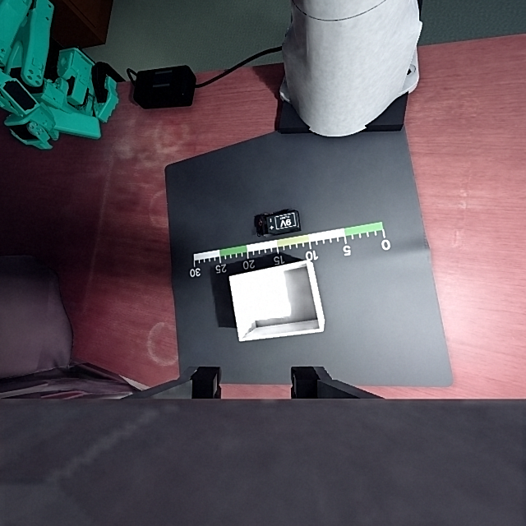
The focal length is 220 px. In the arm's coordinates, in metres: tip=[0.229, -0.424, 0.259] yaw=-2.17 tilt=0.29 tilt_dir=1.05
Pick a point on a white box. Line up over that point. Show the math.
White box: at (293, 296)
Going straight down, the gripper lands at: (306, 311)
Error right in the image ≈ -0.019 m
Error up in the image ≈ 0.021 m
Image right, in the arm's axes = (cos(yaw), sin(yaw)) = (cos(-2.17), sin(-2.17)) = (-0.564, -0.826)
Image up, in the arm's axes = (-sin(yaw), cos(yaw)) = (0.826, -0.564)
Move = error right · image right + error up · image up = -0.019 · (-0.564, -0.826) + 0.021 · (0.826, -0.564) = (0.028, 0.004) m
New position = tip + move = (0.229, -0.424) + (0.028, 0.004) = (0.257, -0.420) m
Length of the move = √(0.028² + 0.004²) = 0.028 m
Lined up before the move (within 0.02 m)? 0.028 ≥ 0.02, so no
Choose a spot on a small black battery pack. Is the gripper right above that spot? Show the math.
Small black battery pack: at (279, 222)
Going straight down, the gripper lands at: (306, 311)
Error right in the image ≈ -0.037 m
Error up in the image ≈ 0.131 m
Image right, in the arm's axes = (cos(yaw), sin(yaw)) = (cos(-2.17), sin(-2.17)) = (-0.564, -0.826)
Image up, in the arm's axes = (-sin(yaw), cos(yaw)) = (0.826, -0.564)
Move = error right · image right + error up · image up = -0.037 · (-0.564, -0.826) + 0.131 · (0.826, -0.564) = (0.129, -0.043) m
New position = tip + move = (0.229, -0.424) + (0.129, -0.043) = (0.358, -0.467) m
Length of the move = √(0.129² + (-0.043)²) = 0.136 m
Lined up (within 0.02 m)? 0.136 ≥ 0.02, so no
